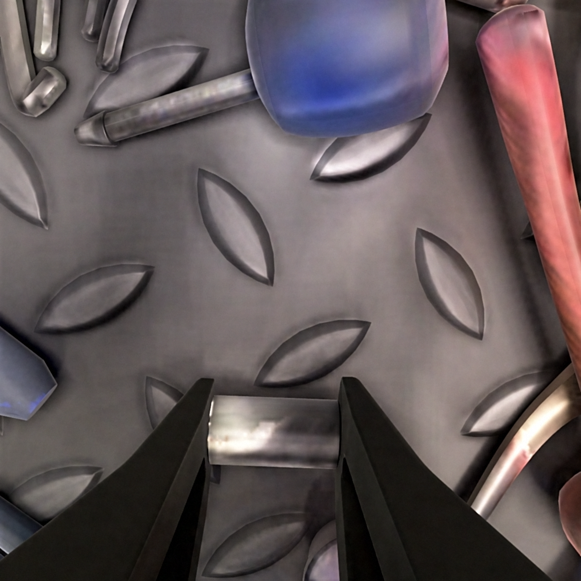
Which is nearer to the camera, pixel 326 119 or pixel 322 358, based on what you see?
pixel 326 119

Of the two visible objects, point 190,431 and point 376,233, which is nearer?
point 190,431

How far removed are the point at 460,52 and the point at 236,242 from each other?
0.06 meters

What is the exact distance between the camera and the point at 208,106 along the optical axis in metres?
0.11

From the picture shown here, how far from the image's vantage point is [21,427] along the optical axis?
0.417ft

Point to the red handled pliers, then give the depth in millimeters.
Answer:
[542, 140], 98 millimeters

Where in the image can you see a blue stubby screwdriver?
(393, 81)

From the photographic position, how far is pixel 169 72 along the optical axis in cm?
11.8

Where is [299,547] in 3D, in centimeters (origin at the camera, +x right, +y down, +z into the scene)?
(0.2, 5.9, 13.4)

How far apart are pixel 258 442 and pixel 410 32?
0.238 feet

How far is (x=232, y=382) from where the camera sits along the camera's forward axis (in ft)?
0.42

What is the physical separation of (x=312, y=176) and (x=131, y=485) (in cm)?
7.5

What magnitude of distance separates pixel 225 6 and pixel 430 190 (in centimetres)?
5.7

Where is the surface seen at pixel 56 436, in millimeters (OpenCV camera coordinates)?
(-51, 32, 128)

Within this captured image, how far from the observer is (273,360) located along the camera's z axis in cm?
12.8

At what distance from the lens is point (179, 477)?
0.260 feet

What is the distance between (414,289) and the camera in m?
0.13

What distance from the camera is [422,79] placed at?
94 millimetres

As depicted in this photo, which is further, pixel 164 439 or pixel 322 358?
pixel 322 358

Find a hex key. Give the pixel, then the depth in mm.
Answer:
(18, 60), 113 mm
